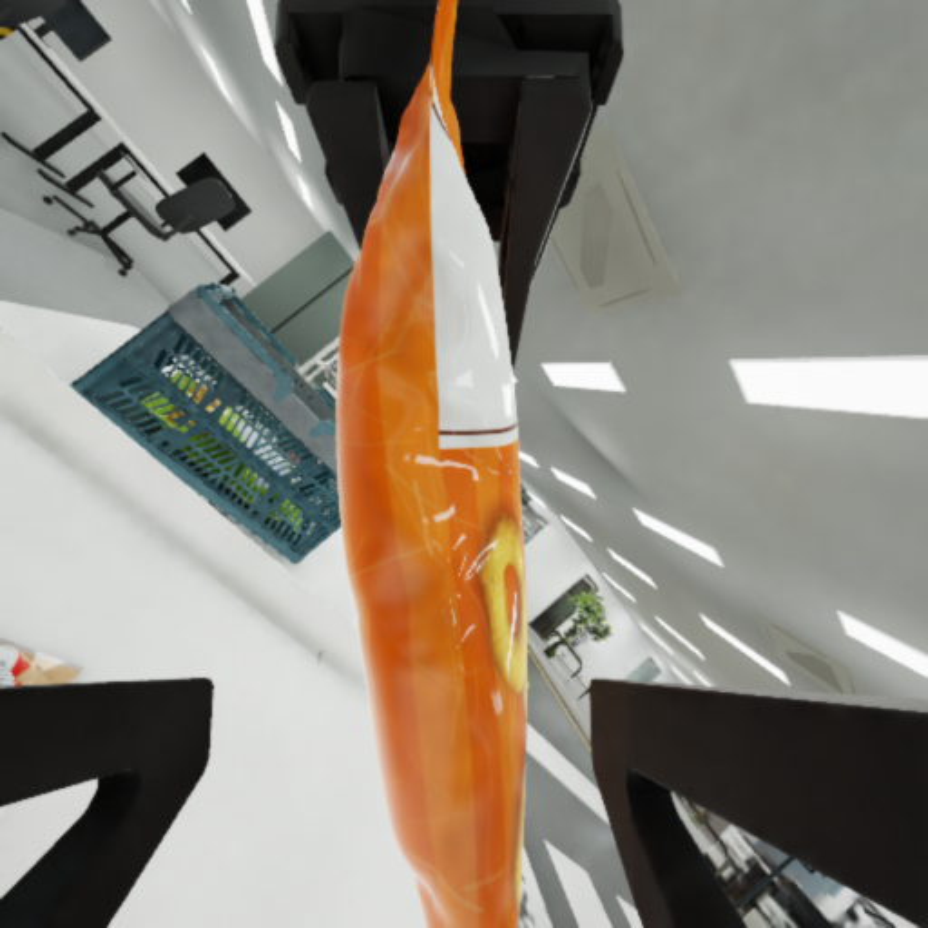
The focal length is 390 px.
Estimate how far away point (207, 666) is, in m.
0.287
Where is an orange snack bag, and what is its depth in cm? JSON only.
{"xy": [463, 629], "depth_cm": 6.8}
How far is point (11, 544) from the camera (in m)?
0.232
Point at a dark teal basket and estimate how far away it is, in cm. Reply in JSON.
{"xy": [232, 327], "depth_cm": 38.6}
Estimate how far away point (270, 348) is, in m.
0.577
